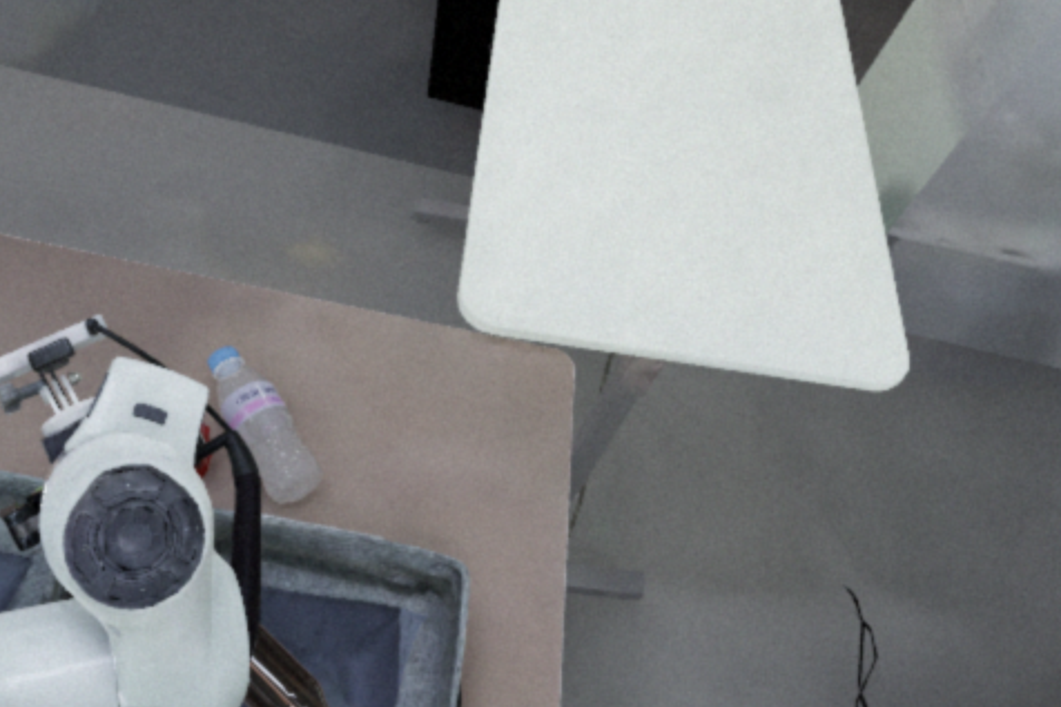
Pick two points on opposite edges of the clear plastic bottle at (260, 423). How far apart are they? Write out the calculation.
True span ≈ 15.7 cm
Opposite edges: (225, 361), (303, 497)
Apparent span = √((303 - 225)² + (497 - 361)²) = 157 px
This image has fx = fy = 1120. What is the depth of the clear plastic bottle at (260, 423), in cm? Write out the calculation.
Depth = focal length · true span / apparent span = 1120 · 15.7 / 157 = 112.0 cm
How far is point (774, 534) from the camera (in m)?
2.211
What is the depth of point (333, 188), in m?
2.515
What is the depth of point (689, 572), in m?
2.115
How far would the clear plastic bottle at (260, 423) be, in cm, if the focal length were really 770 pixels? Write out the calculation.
Depth = focal length · true span / apparent span = 770 · 15.7 / 157 = 77.0 cm
